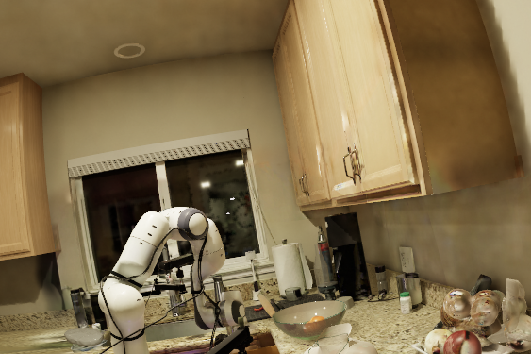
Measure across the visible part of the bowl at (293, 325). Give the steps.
True span ≈ 24.3 cm
Edge pixels: (277, 326), (344, 315)
Apparent span = √((344 - 277)² + (326 - 315)²) = 68 px
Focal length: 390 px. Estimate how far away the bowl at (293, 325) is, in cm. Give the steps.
Depth = focal length · true span / apparent span = 390 · 24.3 / 68 = 139.4 cm
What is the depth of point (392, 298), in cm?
171.1
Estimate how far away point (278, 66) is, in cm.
220.6
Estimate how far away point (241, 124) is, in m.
2.296
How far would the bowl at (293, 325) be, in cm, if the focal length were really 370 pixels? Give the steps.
Depth = focal length · true span / apparent span = 370 · 24.3 / 68 = 132.2 cm
